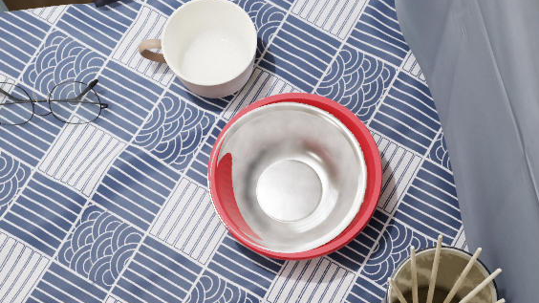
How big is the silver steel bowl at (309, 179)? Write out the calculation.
Real size ≈ 17.0 cm
Opposite edges: (271, 103), (313, 249)
Size in pixels = √((313 − 271)² + (249 − 103)²) = 152 px
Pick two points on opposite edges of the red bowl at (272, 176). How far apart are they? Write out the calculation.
Real size ≈ 18.7 cm
Opposite edges: (208, 176), (383, 176)
Size in pixels = 383 − 208 = 175 px
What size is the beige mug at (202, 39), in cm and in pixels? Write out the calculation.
Real size ≈ 10.7 cm
Opposite edges: (170, 17), (251, 73)
Size in pixels = √((251 − 170)² + (73 − 17)²) = 98 px
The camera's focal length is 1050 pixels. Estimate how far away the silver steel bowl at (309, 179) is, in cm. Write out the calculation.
Distance from the camera = focal length × real size ÷ size in pixels = 1050 × 17.0 ÷ 152 = 117.4 cm
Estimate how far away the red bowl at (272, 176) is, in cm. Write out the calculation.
Distance from the camera = focal length × real size ÷ size in pixels = 1050 × 18.7 ÷ 175 = 112.2 cm
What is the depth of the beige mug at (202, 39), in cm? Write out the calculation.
Distance from the camera = focal length × real size ÷ size in pixels = 1050 × 10.7 ÷ 98 = 114.6 cm
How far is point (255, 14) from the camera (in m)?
1.23
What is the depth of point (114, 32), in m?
1.22
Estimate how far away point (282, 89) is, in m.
1.21
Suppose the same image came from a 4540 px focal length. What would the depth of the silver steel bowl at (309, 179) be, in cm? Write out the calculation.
Distance from the camera = focal length × real size ÷ size in pixels = 4540 × 17.0 ÷ 152 = 507.8 cm
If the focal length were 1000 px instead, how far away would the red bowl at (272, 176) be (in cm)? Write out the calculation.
Distance from the camera = focal length × real size ÷ size in pixels = 1000 × 18.7 ÷ 175 = 106.9 cm
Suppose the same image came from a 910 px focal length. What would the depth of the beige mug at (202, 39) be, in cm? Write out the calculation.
Distance from the camera = focal length × real size ÷ size in pixels = 910 × 10.7 ÷ 98 = 99.4 cm
